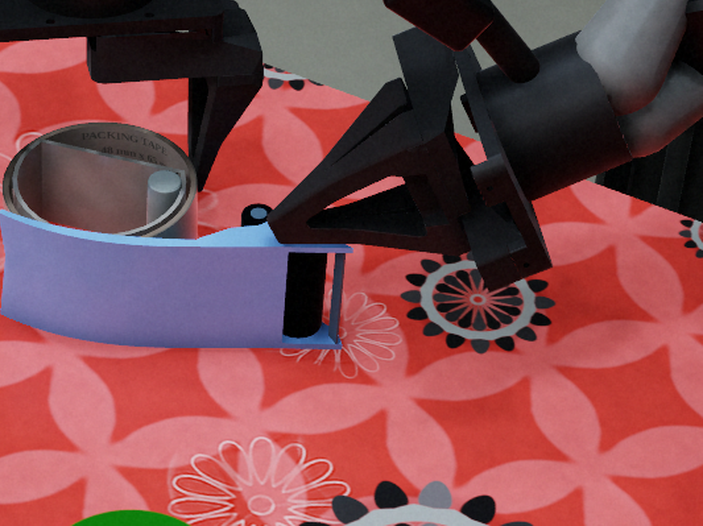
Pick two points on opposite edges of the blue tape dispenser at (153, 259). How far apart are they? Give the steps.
Physical span ≈ 14.6 cm
Edge pixels: (0, 225), (341, 301)
Span in pixels = √((341 - 0)² + (301 - 225)²) = 349 px
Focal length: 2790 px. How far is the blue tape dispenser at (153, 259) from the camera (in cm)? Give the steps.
Distance = focal length · physical span / span in pixels = 2790 · 14.6 / 349 = 116.7 cm
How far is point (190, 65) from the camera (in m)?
1.139
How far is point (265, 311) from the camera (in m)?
1.167
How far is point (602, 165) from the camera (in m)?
1.109
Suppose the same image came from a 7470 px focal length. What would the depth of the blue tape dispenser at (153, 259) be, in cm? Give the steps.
Distance = focal length · physical span / span in pixels = 7470 · 14.6 / 349 = 312.5 cm
